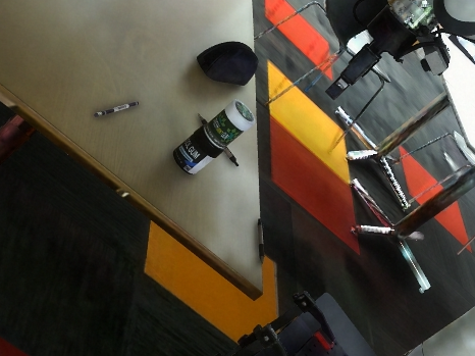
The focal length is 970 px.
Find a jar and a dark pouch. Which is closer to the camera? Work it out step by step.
Jar: pixel (188, 159), depth ≈ 184.5 cm
Dark pouch: pixel (220, 64), depth ≈ 225.1 cm
Depths: 184.5 < 225.1
Answer: jar
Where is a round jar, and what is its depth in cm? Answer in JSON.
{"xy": [221, 133], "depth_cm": 181.4}
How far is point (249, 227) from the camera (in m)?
1.927
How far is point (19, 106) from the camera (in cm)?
157.3
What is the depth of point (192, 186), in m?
1.847
